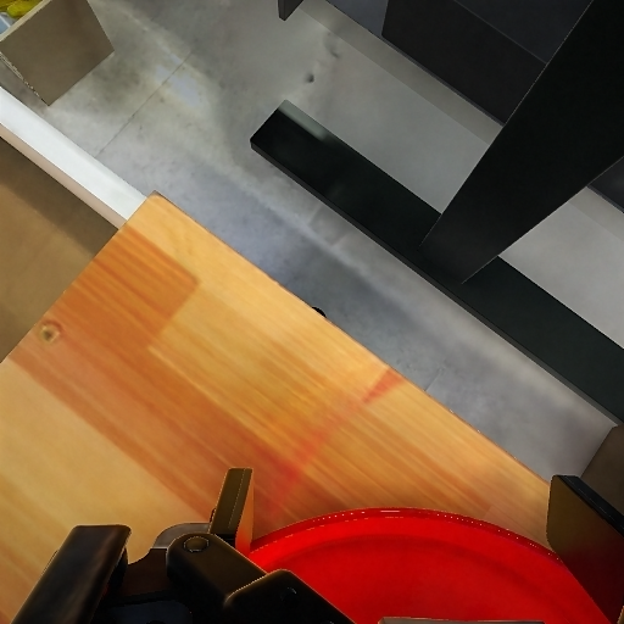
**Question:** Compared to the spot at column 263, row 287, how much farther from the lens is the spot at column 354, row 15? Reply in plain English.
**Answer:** It's 66.2 cm farther away.

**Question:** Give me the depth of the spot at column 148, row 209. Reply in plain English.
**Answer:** Depth: 18.8 cm.

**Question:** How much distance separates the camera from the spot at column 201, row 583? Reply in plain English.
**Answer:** The spot at column 201, row 583 sits about 9.4 cm away.

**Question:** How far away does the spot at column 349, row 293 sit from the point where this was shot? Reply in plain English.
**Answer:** Maybe 76.7 cm.

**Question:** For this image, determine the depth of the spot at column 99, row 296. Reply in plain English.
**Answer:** Its depth is about 18.2 cm.

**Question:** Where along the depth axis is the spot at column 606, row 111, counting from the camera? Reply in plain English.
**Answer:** Its depth is about 33.5 cm.

